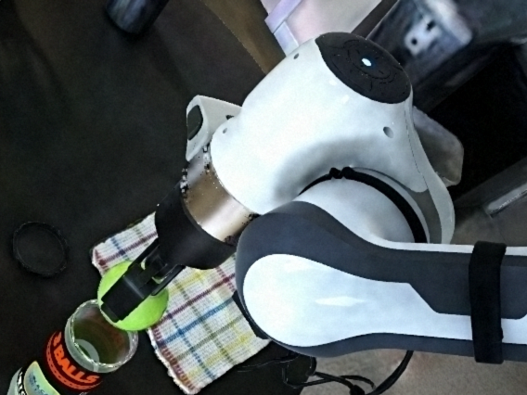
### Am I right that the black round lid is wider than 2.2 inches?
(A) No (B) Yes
B

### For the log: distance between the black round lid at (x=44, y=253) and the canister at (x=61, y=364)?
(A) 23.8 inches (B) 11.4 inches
B

